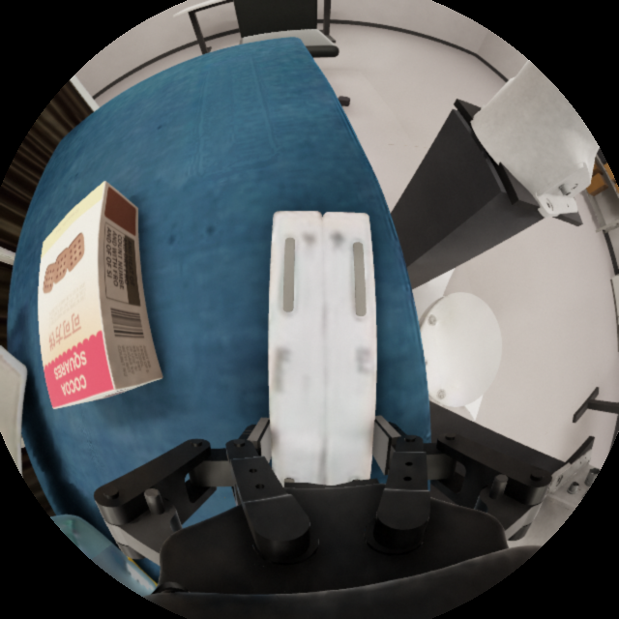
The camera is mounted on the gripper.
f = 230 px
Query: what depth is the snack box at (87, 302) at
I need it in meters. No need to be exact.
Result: 0.09 meters.
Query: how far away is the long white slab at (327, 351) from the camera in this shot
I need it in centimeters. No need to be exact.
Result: 12 centimeters.
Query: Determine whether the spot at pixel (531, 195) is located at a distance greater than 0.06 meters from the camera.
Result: Yes.
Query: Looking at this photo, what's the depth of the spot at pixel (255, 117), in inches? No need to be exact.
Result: 6 inches.
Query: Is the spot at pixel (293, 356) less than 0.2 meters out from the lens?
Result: Yes.
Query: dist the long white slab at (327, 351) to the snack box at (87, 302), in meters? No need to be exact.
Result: 0.15 meters.
